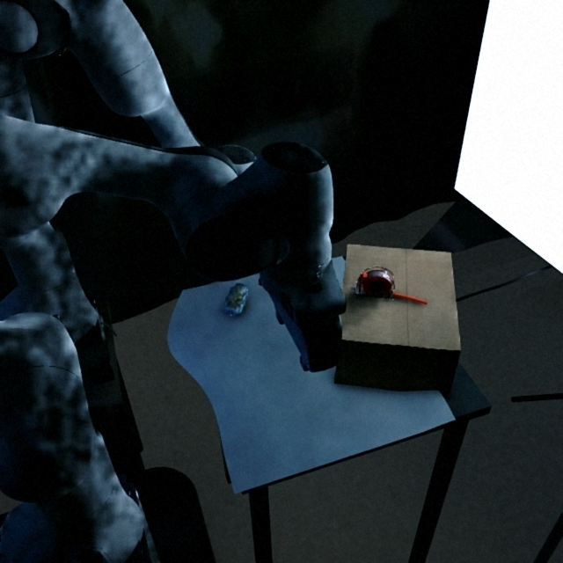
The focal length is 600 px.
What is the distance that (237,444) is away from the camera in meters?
1.053

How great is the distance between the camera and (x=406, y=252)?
49.44 inches

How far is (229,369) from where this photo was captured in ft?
3.890

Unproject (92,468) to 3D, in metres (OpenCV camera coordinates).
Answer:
(-0.238, 0.236, 0.755)

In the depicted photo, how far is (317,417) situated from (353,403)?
7.5 centimetres

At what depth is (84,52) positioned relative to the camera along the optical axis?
88.6 cm

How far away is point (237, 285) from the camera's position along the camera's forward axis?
131.4 cm

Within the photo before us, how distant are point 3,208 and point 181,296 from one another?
859 mm

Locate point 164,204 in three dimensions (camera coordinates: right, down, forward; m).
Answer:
(-0.134, -0.089, 0.690)

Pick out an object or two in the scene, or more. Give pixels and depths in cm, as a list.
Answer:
- tape measure (376,280): 112.2 cm
- crumpled bag (239,296): 129.3 cm

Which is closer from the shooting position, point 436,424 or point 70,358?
point 70,358

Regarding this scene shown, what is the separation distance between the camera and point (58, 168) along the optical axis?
52.9 cm

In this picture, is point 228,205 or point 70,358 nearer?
point 228,205

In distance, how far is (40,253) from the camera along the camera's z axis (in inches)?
43.23

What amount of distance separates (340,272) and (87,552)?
80.8 centimetres

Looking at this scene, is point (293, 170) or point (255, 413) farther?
point (255, 413)

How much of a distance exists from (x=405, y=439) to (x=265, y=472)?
263 millimetres

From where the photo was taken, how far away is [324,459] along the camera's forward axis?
3.371 feet
